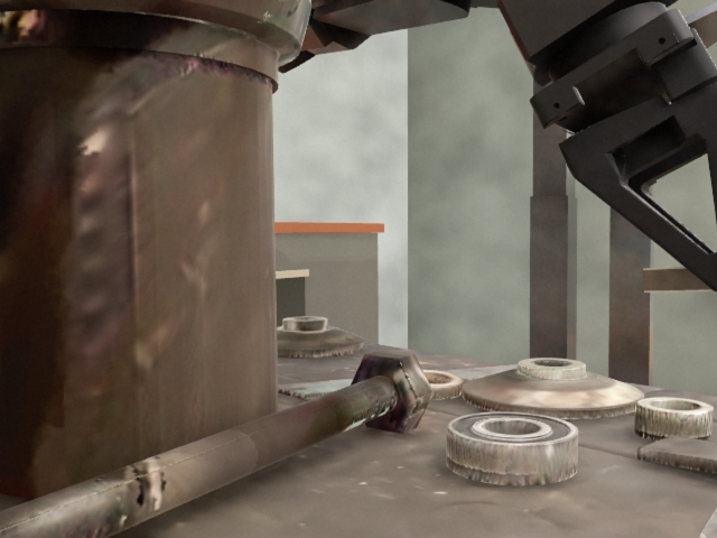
**what depth is the steel bolt at [124, 492] at
Measure in cm. Round it.**
about 17 cm

**what depth is the metal pulley at [318, 339] at
Measure in cm. Round it.**
about 46 cm

**what depth is the sealed ball bearing at [528, 462] at
Measure in cm. Round it.**
about 21 cm

**what depth is the spot at [114, 233] at
Measure in cm. Round it.**
about 21 cm

**what depth is the spot at [394, 15] at
Measure in cm. Round it.**
about 42 cm

**what depth is the spot at [486, 2] at
Measure in cm. Round it.**
about 39 cm

**Determine whether the spot at [613, 397] is positioned at a distance of less than 20 cm from the camera.**
no

**Which one is closer to the lens, the spot at [17, 373] or the spot at [512, 405], in this image?**
the spot at [17, 373]

